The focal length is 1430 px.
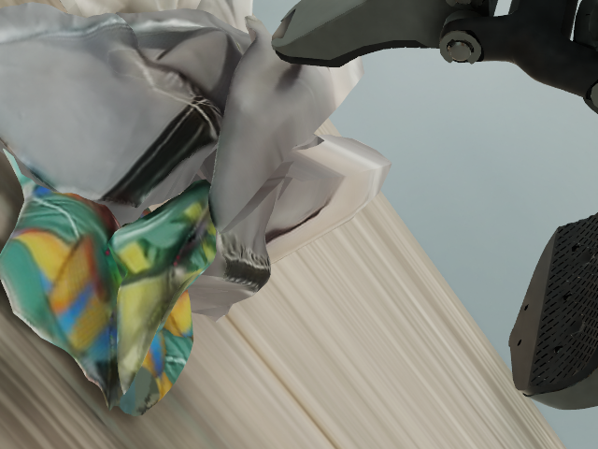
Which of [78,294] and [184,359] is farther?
[184,359]

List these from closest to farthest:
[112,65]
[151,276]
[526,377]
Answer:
[526,377] < [151,276] < [112,65]

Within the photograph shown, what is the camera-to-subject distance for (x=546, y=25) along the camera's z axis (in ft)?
0.975

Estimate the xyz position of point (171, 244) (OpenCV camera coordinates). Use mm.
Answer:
(-35, 6, 398)

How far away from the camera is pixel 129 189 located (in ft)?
1.322

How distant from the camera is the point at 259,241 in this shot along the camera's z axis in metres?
0.424

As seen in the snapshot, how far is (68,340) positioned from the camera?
1.305ft

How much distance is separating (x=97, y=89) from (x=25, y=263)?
0.194ft

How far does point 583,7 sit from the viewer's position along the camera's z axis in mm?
314

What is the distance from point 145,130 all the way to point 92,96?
0.73 inches

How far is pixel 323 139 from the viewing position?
491mm

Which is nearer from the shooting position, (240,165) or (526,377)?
(526,377)

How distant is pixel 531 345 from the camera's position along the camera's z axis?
36.7 cm

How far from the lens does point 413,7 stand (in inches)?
12.16

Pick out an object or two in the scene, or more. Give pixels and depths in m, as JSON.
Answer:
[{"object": "teal patterned fabric scrap", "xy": [70, 277], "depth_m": 0.396}]

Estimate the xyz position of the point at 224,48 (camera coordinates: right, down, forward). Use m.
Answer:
(-0.022, -0.053, 0.431)

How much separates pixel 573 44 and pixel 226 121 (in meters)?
0.138
